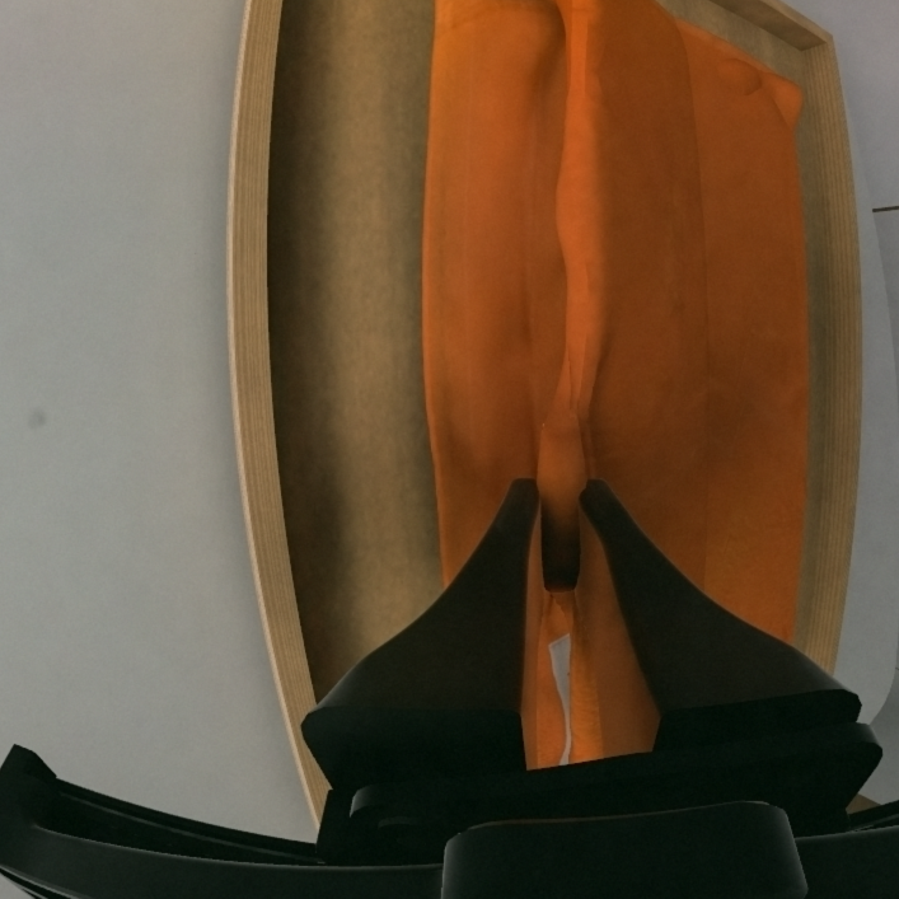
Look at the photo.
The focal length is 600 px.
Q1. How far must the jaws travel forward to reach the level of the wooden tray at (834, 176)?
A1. Around 7.0 in forward.

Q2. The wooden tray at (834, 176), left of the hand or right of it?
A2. My answer: right.

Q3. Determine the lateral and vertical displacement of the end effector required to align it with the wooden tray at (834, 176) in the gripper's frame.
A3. You'd move 5.7 in right and 2.5 in up.

